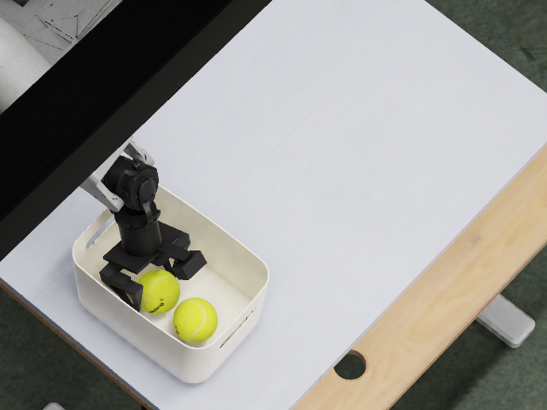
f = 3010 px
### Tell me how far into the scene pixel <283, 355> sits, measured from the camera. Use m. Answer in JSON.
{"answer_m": 4.44}

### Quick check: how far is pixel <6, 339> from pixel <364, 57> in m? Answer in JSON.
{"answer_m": 0.87}

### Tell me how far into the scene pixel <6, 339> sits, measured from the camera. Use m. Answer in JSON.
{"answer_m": 5.13}

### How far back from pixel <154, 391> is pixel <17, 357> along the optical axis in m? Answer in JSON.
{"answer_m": 0.71}

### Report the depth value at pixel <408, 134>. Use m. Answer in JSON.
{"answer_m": 4.63}

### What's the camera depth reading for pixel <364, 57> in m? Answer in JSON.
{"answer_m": 4.69}

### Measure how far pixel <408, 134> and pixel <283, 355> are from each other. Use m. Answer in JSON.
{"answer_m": 0.43}

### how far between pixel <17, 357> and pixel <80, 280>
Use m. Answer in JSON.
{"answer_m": 0.78}

